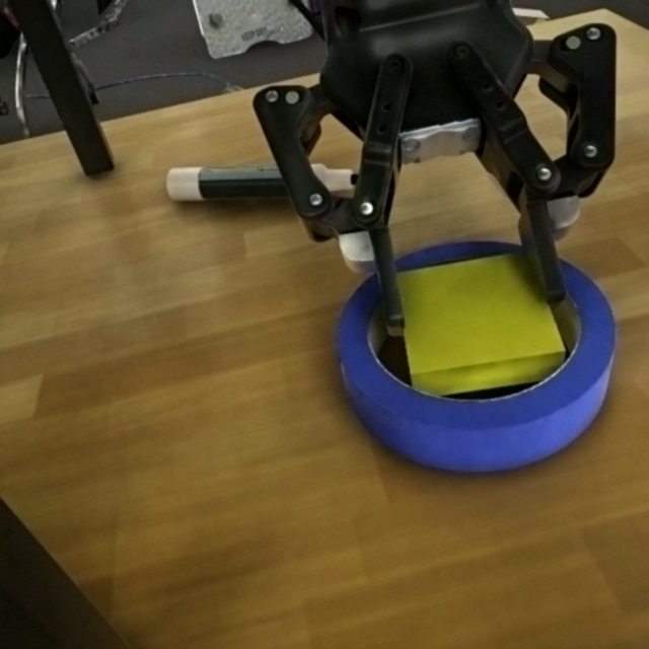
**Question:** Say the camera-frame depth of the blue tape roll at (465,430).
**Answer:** about 200 millimetres

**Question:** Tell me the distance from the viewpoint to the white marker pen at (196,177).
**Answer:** about 369 millimetres

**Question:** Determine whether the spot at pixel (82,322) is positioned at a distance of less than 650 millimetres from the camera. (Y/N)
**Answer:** Y

